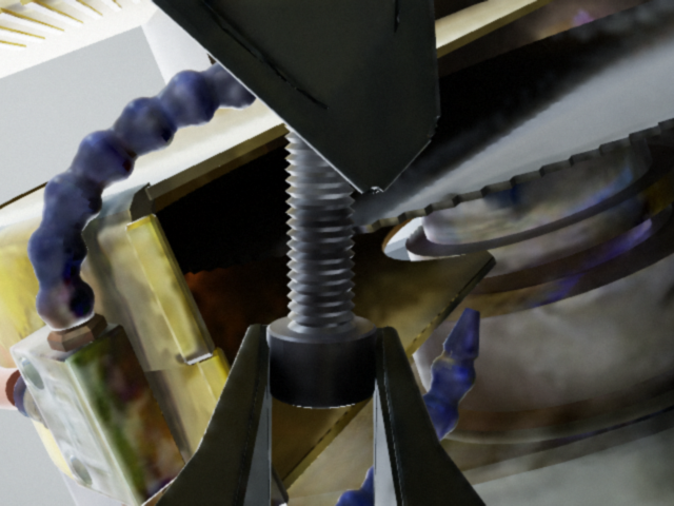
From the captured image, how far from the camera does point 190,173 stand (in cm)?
27.1

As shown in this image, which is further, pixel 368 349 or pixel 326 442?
pixel 326 442

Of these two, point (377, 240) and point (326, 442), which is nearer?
point (326, 442)

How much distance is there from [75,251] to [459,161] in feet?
0.47

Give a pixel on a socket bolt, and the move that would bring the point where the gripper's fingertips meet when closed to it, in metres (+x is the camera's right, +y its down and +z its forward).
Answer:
(331,343), offset (0.001, -0.010, -0.018)

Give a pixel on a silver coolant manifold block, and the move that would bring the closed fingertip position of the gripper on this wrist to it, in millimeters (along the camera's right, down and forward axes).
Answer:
(118, 413), offset (-59, 22, 119)

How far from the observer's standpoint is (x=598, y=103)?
343 mm

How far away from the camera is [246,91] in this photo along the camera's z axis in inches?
10.36

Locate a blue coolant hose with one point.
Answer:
(453,365)

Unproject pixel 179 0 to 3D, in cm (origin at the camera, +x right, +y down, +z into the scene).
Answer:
(-1.7, -2.8, 10.4)

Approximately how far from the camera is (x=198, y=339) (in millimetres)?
259

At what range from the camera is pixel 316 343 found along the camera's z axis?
13.0 cm

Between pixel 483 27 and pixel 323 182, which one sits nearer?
pixel 323 182

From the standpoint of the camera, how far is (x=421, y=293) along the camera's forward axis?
0.40 metres

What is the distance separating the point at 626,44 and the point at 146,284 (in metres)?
0.30

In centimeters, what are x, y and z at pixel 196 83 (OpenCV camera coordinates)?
(-3.8, -4.6, 25.8)

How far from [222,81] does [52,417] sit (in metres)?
0.11

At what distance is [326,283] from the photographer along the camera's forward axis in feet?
0.43

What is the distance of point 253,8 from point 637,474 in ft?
1.16

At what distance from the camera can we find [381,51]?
0.358 ft
